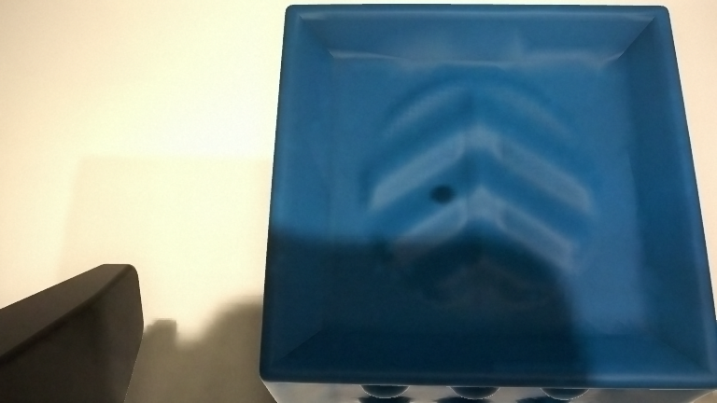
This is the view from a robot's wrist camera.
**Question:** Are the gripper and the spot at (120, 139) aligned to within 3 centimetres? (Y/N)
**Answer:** N.

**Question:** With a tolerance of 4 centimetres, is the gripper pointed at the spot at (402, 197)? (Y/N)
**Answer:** Y.

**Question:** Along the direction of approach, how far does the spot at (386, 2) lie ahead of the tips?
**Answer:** About 9.0 centimetres.

